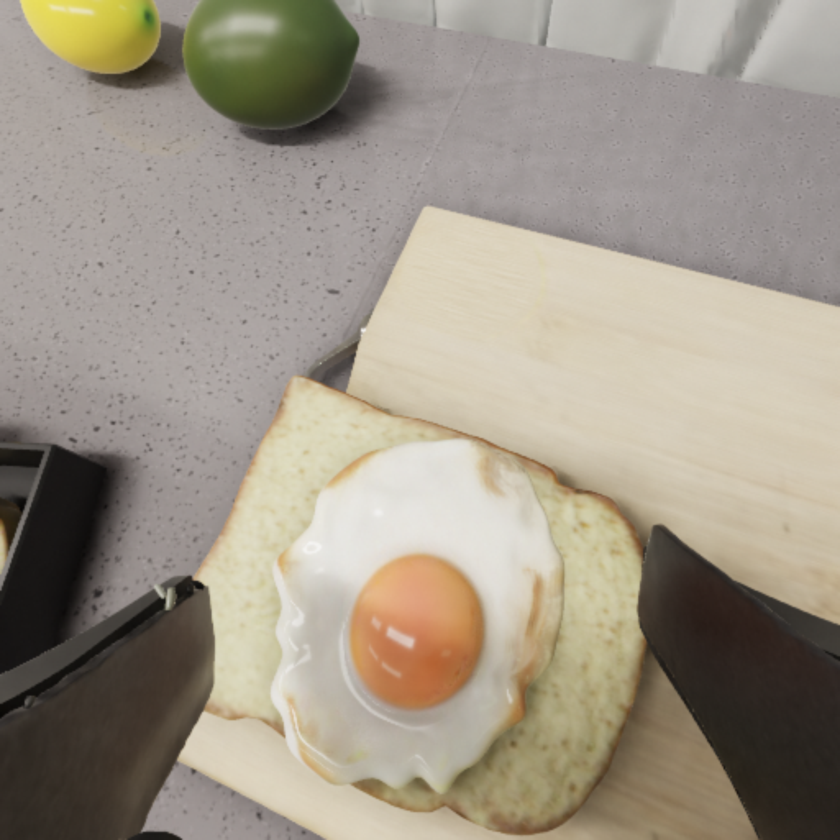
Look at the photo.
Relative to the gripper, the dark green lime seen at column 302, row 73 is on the left.
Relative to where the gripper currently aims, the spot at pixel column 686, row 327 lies 11 cm right and 6 cm up.
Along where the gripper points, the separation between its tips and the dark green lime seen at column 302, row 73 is 17 cm.
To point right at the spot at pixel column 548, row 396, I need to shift 5 cm right and 3 cm up.
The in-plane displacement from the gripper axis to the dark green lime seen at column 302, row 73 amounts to 5 cm left and 17 cm up.
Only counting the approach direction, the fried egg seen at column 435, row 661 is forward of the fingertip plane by 1 cm.
